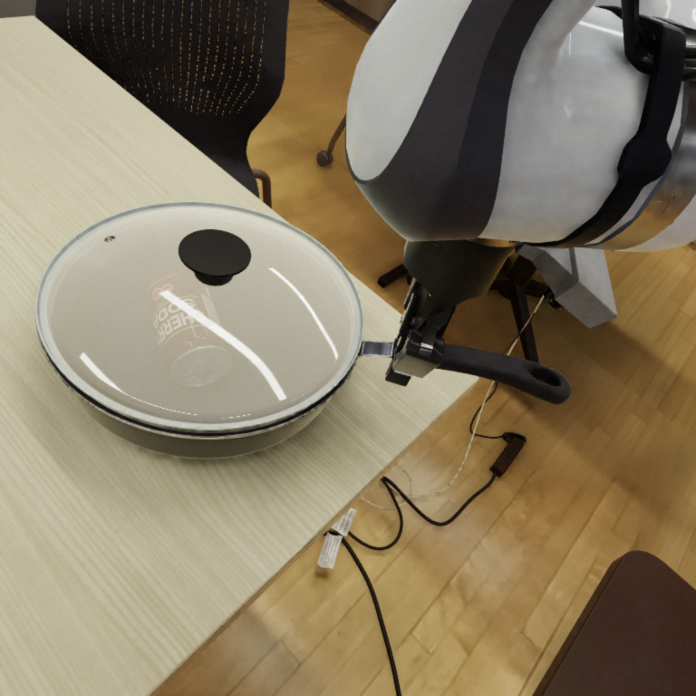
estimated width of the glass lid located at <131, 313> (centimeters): 27.2
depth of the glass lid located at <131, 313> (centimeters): 42.3
